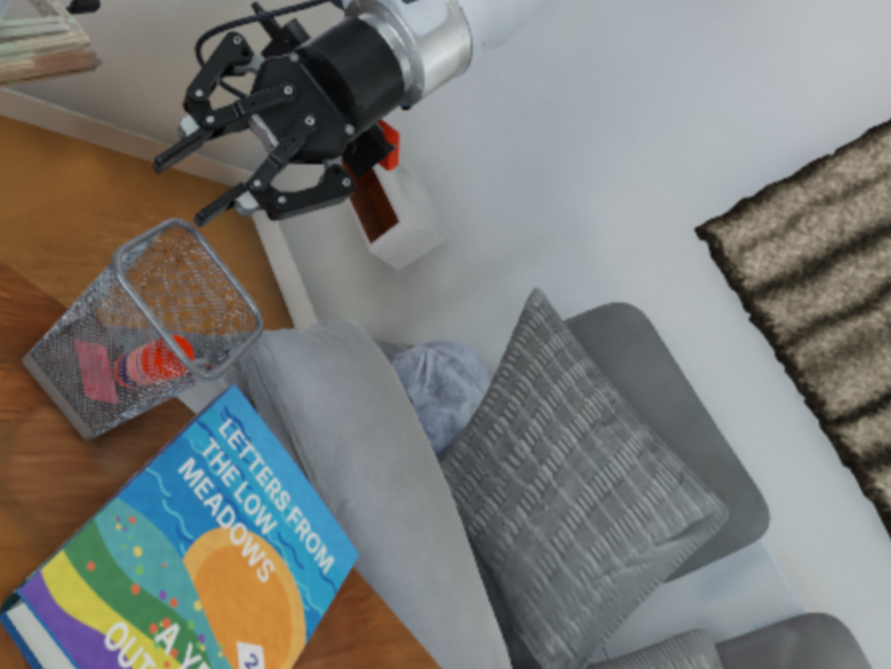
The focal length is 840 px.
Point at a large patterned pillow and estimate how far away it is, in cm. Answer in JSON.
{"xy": [563, 439], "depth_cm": 169.9}
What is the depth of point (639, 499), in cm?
165.9
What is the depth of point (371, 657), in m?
0.678
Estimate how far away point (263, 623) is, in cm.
54.8
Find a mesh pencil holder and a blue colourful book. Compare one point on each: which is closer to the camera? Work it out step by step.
Mesh pencil holder: pixel (97, 419), depth ~ 58.0 cm
Blue colourful book: pixel (111, 631), depth ~ 47.1 cm
Depths: 47.1 < 58.0
Closer: blue colourful book
